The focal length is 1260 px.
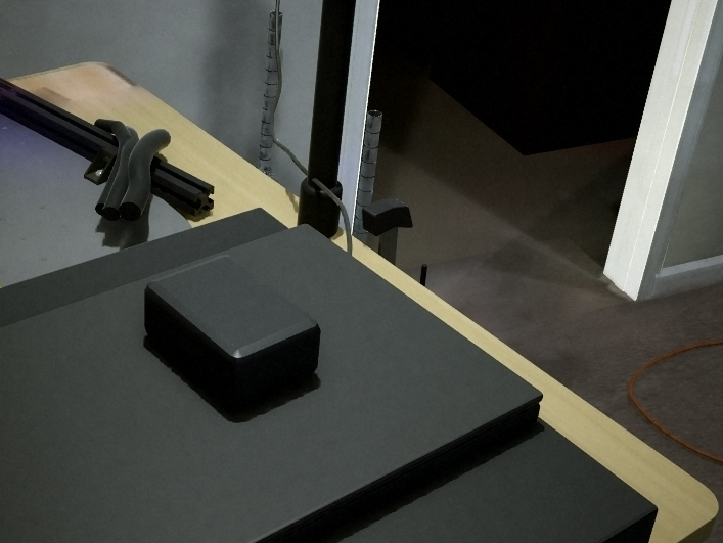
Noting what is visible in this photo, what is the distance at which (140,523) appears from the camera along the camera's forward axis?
2.298ft

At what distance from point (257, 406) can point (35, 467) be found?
0.465ft

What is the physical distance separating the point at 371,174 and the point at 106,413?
3.899ft

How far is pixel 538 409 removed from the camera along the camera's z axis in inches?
32.94

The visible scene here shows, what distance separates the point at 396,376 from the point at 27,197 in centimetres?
50.7

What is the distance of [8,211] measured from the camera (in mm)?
1162

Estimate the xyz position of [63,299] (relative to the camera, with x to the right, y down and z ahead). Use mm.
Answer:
(-217, 20, 918)

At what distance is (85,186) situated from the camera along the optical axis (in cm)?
121.2

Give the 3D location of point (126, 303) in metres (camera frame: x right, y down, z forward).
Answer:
(-0.163, 0.022, 0.875)

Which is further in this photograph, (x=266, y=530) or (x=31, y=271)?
(x=31, y=271)

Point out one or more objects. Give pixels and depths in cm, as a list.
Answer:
- dark grey box [227, 348]: 77.1 cm

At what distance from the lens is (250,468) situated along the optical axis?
2.445ft

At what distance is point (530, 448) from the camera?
32.46 inches

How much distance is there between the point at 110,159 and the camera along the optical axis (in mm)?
1218

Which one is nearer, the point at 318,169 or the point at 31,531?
the point at 31,531

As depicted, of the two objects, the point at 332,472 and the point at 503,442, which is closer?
the point at 332,472

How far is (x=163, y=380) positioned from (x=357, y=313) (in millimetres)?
155

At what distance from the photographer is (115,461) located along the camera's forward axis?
74.0 cm
